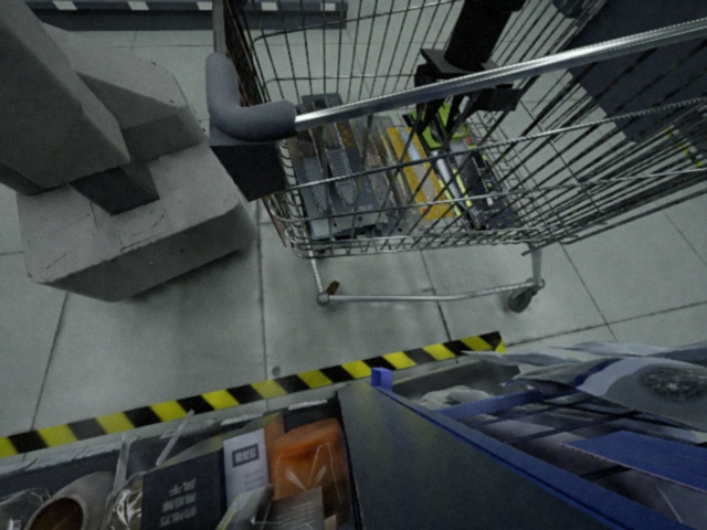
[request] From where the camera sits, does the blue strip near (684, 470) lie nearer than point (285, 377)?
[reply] yes
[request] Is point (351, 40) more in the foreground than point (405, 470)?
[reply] no
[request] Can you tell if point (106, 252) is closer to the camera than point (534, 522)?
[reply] no
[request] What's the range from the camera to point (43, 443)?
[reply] about 62.5 centimetres
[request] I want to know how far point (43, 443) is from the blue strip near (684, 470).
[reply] about 115.0 centimetres
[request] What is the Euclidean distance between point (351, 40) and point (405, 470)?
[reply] about 200.4 centimetres
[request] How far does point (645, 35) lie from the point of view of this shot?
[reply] about 13.2 centimetres
